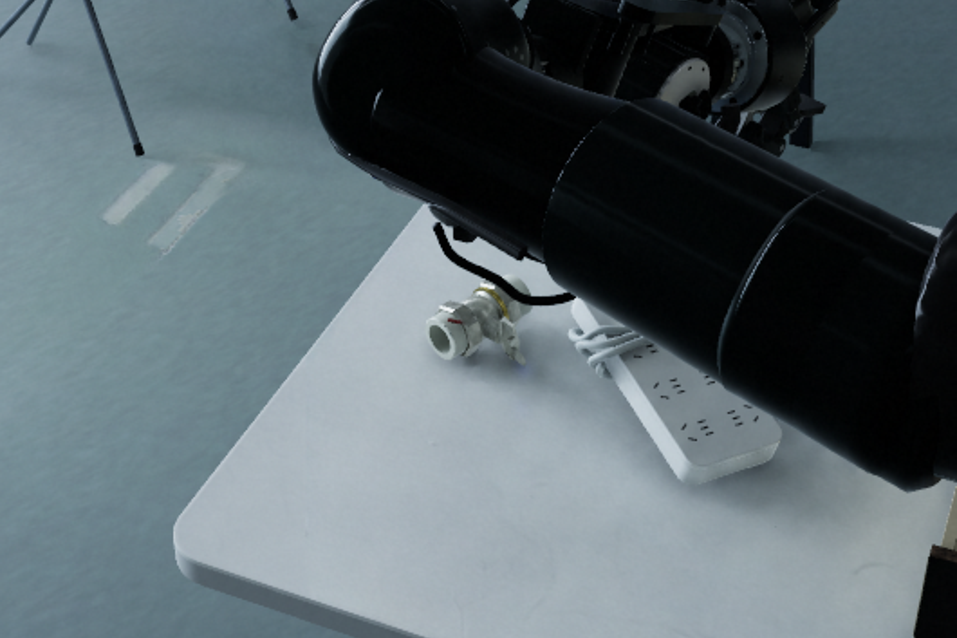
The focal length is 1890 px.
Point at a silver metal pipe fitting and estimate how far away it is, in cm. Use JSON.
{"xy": [472, 313], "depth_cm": 149.8}
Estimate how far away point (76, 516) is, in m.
2.45
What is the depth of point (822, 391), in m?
0.69
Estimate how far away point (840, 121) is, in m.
3.14
